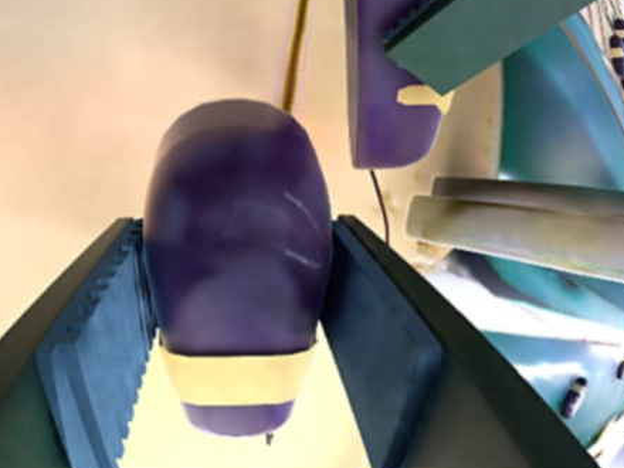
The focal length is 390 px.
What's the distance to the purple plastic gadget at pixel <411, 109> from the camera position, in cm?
approximately 12.0 centimeters
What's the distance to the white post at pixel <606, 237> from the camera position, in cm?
approximately 15.5 centimeters
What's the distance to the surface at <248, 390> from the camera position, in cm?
approximately 8.1 centimeters
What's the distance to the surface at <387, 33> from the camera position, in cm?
approximately 9.2 centimeters
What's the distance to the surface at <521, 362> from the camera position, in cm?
approximately 53.9 centimeters
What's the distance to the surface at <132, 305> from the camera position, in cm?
approximately 5.8 centimeters
